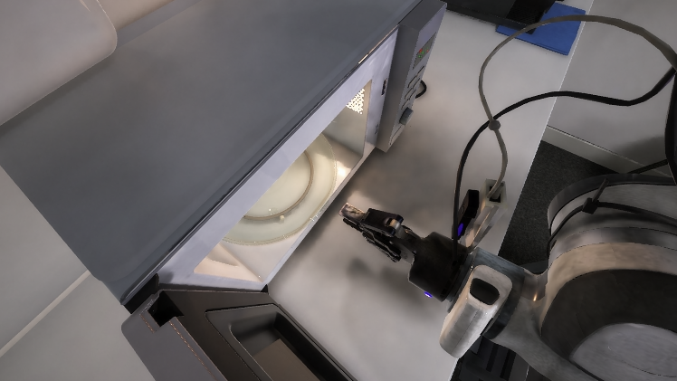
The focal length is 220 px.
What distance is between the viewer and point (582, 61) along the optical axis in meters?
1.150

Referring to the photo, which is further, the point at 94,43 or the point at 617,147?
the point at 617,147

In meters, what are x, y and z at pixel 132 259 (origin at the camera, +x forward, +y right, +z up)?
(0.153, -0.138, -0.046)

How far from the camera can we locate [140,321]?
0.137 metres

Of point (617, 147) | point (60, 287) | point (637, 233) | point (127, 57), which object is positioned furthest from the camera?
point (617, 147)

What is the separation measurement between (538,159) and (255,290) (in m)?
1.913

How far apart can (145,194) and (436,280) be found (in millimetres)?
289

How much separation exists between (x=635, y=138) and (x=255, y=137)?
2095mm

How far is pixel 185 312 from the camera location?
0.151m

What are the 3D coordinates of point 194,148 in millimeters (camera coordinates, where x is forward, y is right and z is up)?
(190, -121, 35)

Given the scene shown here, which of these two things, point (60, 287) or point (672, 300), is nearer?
point (672, 300)

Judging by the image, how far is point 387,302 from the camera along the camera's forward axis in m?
0.364

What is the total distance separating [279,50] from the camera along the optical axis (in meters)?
0.242

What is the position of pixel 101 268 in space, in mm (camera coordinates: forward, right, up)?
(151, -156, -51)

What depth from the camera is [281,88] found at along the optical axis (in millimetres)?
217

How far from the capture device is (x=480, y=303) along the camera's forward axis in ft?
0.634

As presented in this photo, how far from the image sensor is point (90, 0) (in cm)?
17.4

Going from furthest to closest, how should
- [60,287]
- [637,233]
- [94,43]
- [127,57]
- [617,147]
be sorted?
[617,147] > [60,287] > [127,57] > [94,43] > [637,233]

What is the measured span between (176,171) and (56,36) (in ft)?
0.407

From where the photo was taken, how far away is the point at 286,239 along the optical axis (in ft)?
1.222

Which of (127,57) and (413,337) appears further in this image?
(413,337)

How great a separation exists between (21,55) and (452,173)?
0.548 metres

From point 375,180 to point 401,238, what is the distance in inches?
7.93
